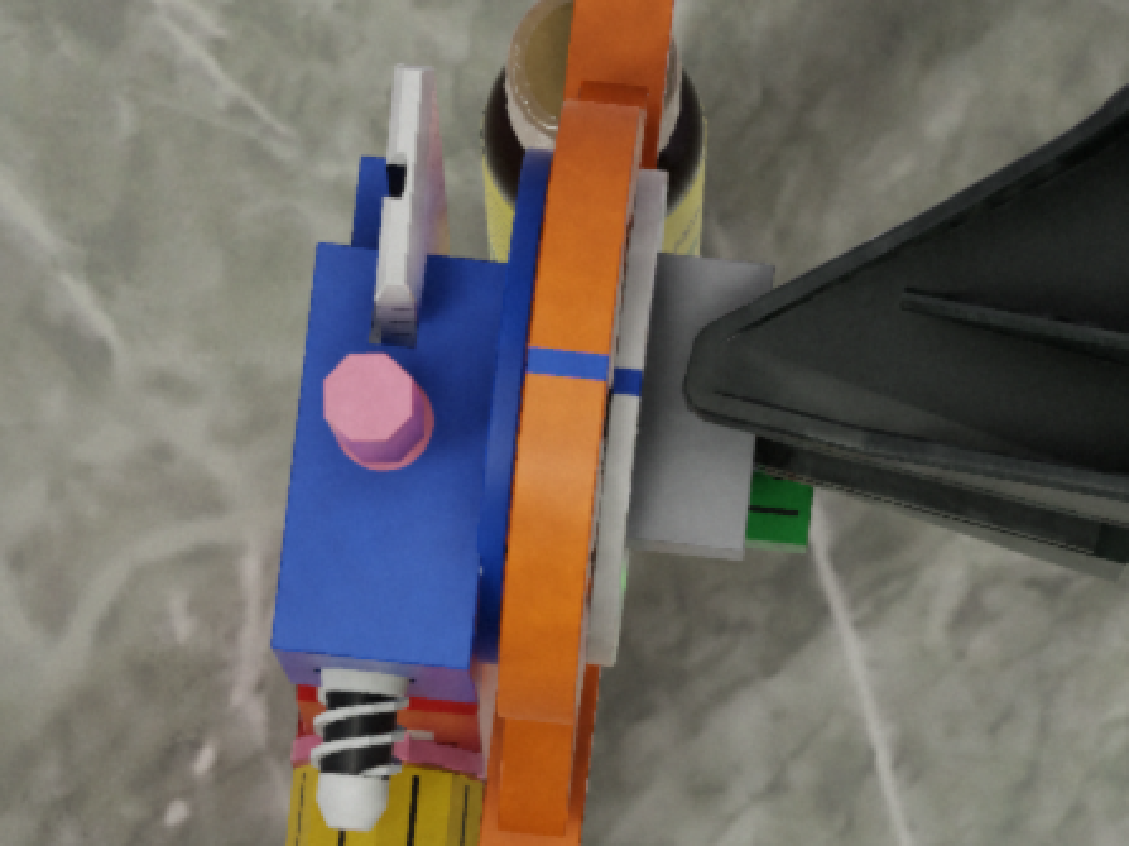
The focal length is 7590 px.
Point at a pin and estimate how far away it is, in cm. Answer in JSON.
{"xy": [387, 395], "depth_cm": 110.8}
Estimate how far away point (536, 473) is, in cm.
112.5
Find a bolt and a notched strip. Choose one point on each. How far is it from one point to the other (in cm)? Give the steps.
Bolt: pixel (344, 799), depth: about 115.9 cm
Notched strip: pixel (418, 178), depth: about 112.8 cm
Offset across the image: about 9.5 cm
Depth offset = 115.9 - 112.8 = 3.1 cm
Straight-line distance = sqrt(offset across the image^2 + depth offset^2) = sqrt(9.5^2 + 3.1^2) = 10.0 cm
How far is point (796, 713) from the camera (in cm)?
138.1
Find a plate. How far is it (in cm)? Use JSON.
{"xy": [703, 496], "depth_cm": 114.4}
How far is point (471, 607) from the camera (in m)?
1.138
